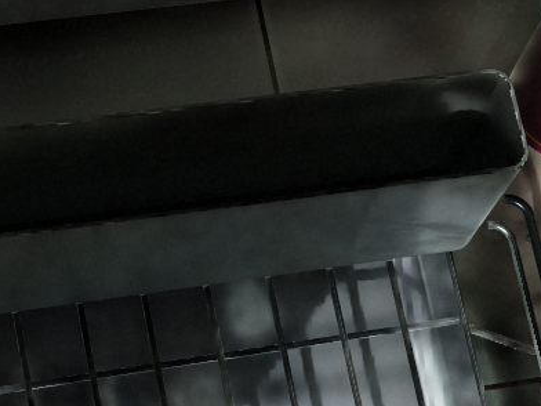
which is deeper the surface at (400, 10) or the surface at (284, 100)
The surface at (400, 10).
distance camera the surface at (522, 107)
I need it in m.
Approximately 1.179 meters.
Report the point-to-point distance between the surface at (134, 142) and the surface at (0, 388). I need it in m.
Approximately 0.132 meters.
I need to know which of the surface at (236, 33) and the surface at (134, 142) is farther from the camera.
The surface at (236, 33).
